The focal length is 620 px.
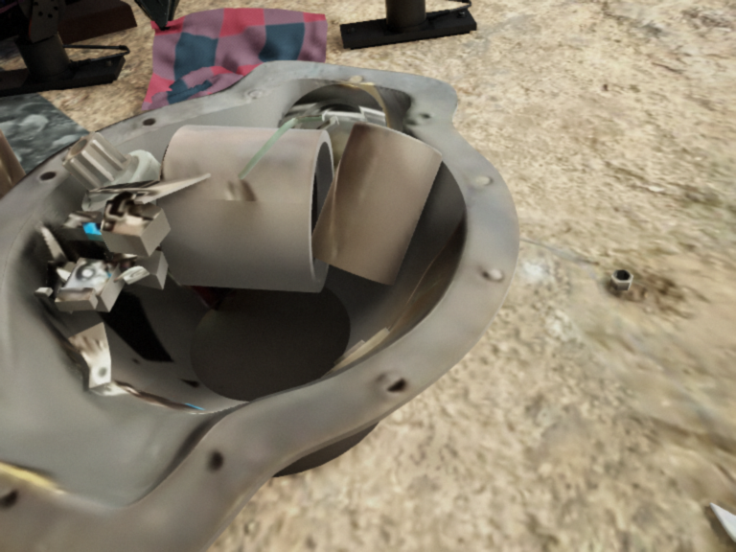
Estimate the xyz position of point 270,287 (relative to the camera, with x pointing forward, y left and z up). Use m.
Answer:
(0.435, 0.069, -0.008)

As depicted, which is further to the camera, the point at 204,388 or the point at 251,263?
the point at 204,388

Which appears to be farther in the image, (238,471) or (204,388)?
(204,388)

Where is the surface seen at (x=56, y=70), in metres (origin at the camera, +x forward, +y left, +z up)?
(0.940, 0.476, 0.313)

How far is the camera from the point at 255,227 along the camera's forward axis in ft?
1.293

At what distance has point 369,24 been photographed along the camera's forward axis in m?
0.986

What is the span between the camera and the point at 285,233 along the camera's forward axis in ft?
1.292

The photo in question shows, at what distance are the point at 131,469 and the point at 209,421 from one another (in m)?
0.044

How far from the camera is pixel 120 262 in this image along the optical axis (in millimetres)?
398

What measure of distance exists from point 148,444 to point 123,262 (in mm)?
127

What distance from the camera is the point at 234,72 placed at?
35.08 inches

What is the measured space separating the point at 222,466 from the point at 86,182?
0.827ft

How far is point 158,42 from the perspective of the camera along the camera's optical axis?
89.8 cm

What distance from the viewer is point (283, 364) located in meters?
0.453

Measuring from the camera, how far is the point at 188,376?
1.469 feet

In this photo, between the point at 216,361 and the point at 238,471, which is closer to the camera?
the point at 238,471

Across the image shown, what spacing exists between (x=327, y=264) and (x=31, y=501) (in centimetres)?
26.7
